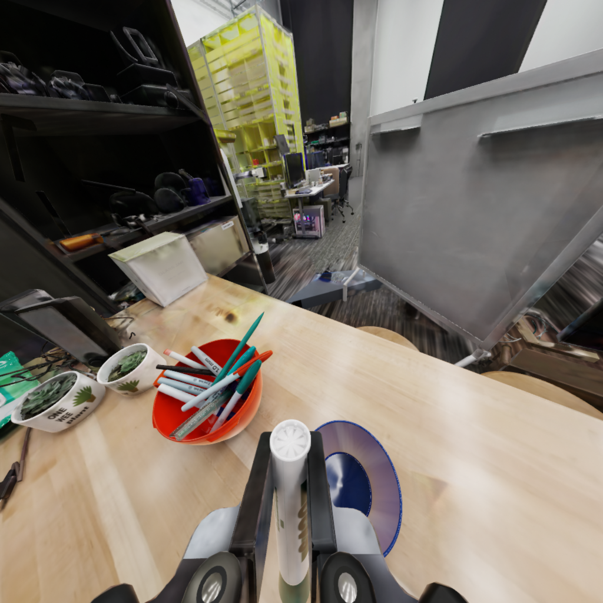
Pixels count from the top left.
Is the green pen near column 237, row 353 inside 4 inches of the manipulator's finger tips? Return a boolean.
False
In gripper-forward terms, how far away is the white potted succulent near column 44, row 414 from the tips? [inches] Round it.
7 inches or so.
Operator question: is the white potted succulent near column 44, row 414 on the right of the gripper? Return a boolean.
False
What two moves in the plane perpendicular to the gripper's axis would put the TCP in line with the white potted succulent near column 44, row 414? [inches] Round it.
Move the gripper 15 inches to the left and 5 inches down.
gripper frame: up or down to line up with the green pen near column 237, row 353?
In the tool frame, pointing straight at the green pen near column 237, row 353 requires the gripper to move down.
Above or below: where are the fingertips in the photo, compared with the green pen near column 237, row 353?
In the photo, the fingertips are below the green pen near column 237, row 353.
